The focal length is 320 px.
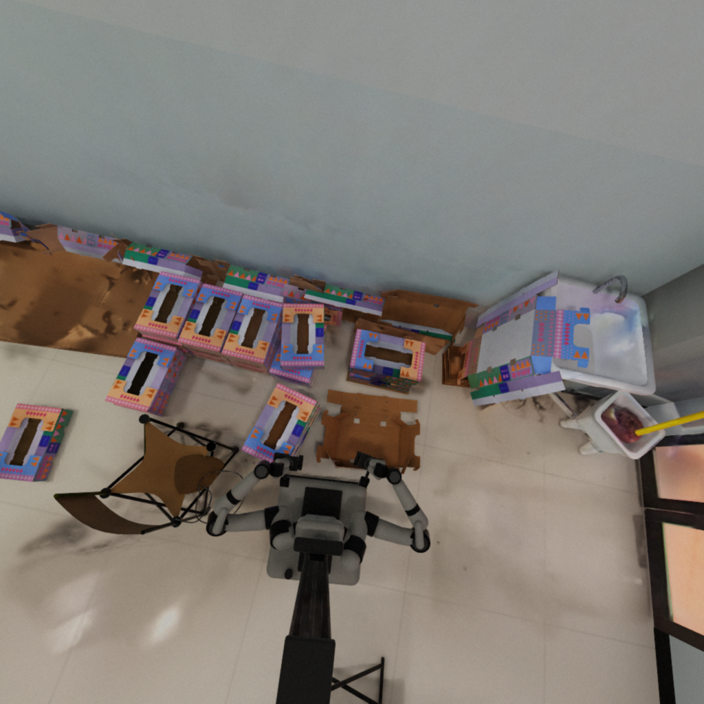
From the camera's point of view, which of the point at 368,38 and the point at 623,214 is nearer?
the point at 368,38

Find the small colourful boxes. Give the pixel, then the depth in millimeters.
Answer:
[157,364], 1882 millimeters

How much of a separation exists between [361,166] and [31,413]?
2.222m

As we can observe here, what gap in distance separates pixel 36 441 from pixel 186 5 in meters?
2.148

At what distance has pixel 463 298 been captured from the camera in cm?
202.2

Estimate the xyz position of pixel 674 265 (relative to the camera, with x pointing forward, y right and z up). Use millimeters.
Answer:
(1427, 1422, 384)

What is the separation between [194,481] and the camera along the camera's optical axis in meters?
1.554

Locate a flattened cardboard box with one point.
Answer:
(337,435)

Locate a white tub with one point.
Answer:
(606, 443)

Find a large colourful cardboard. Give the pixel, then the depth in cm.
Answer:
(504, 342), 167.3 cm

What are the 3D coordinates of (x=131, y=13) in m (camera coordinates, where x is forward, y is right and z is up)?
(0.979, -0.667, 1.025)

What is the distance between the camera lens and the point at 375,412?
2.091 meters

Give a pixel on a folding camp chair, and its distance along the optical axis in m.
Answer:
[157,474], 1.595 m

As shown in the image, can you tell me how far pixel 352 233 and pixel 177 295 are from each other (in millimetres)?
1188

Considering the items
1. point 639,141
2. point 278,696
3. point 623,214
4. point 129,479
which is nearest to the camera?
point 278,696

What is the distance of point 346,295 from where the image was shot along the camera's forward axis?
2053 mm

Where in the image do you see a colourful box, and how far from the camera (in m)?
(300, 348), 1.987 m

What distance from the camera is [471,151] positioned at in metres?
1.150

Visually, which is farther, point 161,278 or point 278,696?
point 161,278

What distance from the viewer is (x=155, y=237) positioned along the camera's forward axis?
6.957ft

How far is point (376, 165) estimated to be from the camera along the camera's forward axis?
1282 mm

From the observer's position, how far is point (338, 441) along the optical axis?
2013 millimetres

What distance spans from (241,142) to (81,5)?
541 mm
